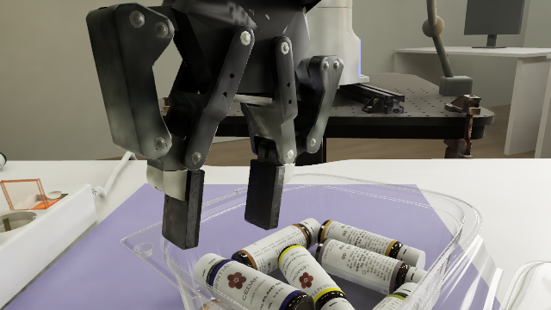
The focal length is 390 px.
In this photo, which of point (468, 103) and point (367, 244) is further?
point (468, 103)

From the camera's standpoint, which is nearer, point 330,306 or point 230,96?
point 230,96

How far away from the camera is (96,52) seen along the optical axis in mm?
153

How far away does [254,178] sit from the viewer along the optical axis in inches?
8.85

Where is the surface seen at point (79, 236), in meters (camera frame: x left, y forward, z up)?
(0.183, 0.362, -0.076)

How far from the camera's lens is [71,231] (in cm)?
34.8

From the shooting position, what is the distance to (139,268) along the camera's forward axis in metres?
0.305

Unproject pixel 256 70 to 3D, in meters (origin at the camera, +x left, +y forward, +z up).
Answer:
(0.009, 0.189, 0.041)

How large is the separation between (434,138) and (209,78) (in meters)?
0.559

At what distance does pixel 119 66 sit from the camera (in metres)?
0.143

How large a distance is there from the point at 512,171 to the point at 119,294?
464 mm

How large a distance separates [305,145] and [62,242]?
0.242 m

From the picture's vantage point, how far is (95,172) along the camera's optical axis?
0.538 metres

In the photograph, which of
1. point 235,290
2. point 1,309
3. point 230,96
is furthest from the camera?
point 1,309

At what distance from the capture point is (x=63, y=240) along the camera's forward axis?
33.5 centimetres

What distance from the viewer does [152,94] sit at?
0.150 meters

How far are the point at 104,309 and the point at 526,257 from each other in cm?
31.5
